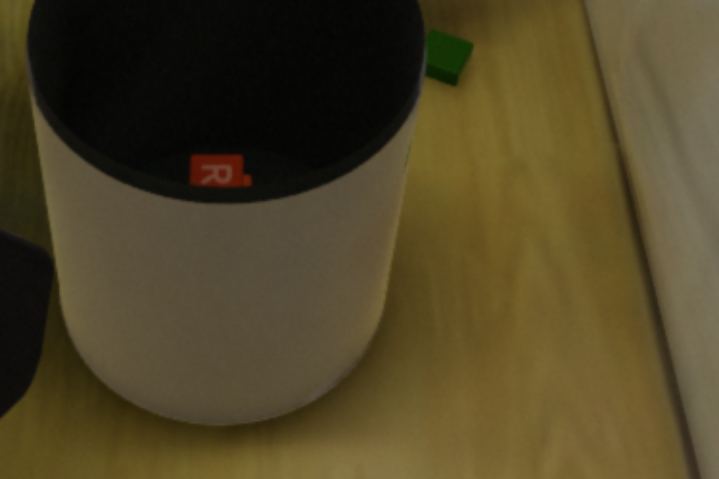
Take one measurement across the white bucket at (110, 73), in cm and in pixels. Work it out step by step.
True span ≈ 16.9 cm
Edge pixels: (40, 159), (409, 159)
Span in the image = 409 - 40 = 369 px
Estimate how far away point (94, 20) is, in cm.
74.2
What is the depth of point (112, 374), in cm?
76.3
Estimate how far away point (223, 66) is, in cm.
82.5
